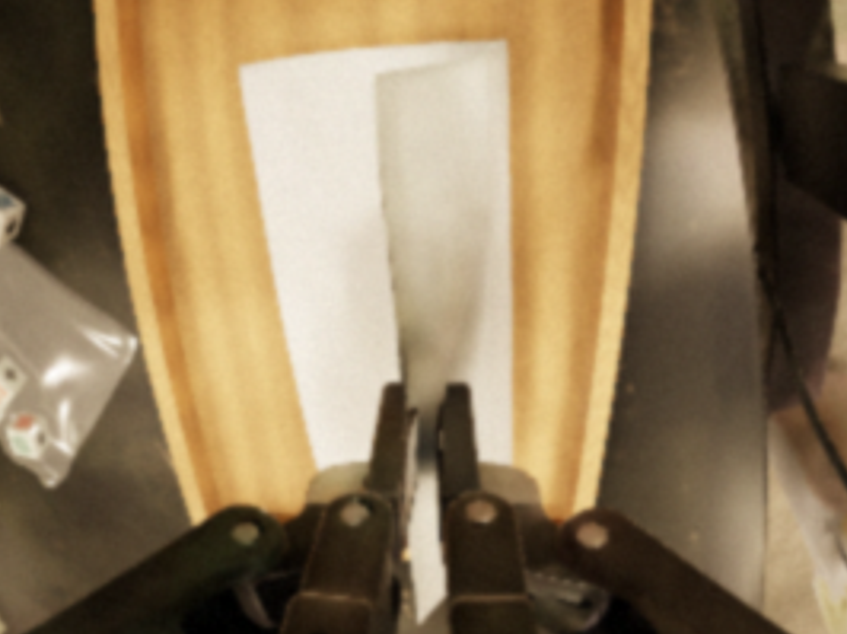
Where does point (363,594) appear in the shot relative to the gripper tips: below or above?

Below.

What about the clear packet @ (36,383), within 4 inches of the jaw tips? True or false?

False.

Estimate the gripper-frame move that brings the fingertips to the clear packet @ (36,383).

Left: 6.8 inches, then down: 2.0 inches, then forward: 2.8 inches.

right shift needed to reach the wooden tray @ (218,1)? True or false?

False.

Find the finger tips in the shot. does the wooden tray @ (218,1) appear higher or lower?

Higher.

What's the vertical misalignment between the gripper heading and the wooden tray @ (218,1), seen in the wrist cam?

Up: 3.7 inches.

